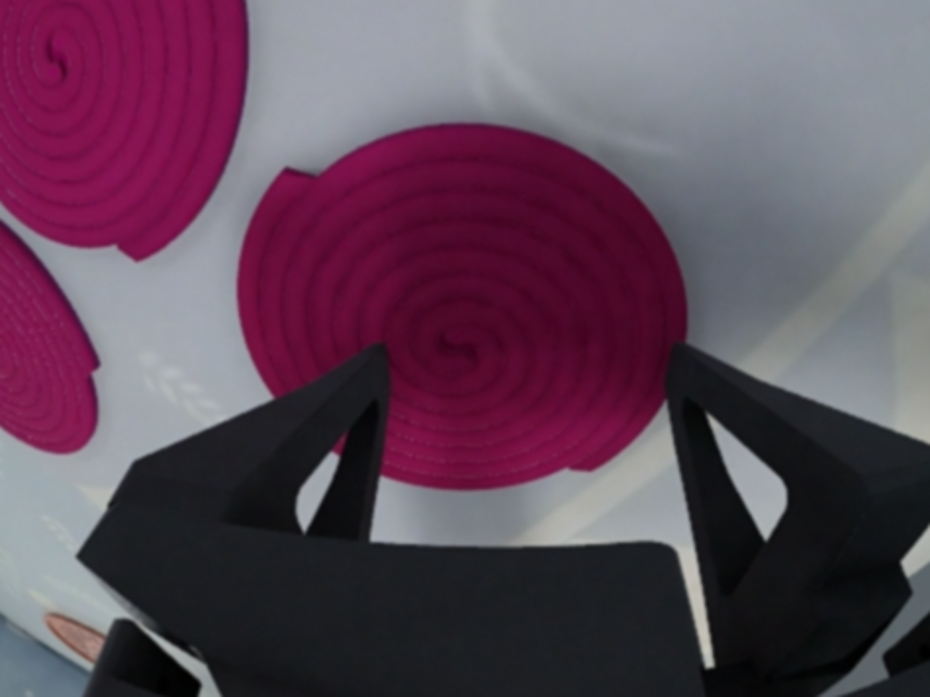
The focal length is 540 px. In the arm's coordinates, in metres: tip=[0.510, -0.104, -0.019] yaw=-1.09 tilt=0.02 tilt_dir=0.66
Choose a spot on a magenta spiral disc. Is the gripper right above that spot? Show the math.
Magenta spiral disc: at (136, 28)
Spot straight below the gripper: (528, 336)
Gap right in the image: about -0.098 m
Gap up in the image: about 0.088 m
Image right, in the arm's axes = (cos(yaw), sin(yaw)) = (cos(-1.09), sin(-1.09)) = (0.462, -0.887)
Image up, in the arm's axes = (-sin(yaw), cos(yaw)) = (0.887, 0.462)
Move = gap right * image right + gap up * image up = -0.098 * (0.462, -0.887) + 0.088 * (0.887, 0.462) = (0.033, 0.128) m
Goal = tip + move = (0.510, -0.104) + (0.033, 0.128) = (0.543, 0.024) m
Length of the move = sqrt(0.033^2 + 0.128^2) = 0.132 m
Lined up (within 0.02 m)? 0.132 >= 0.02, so no
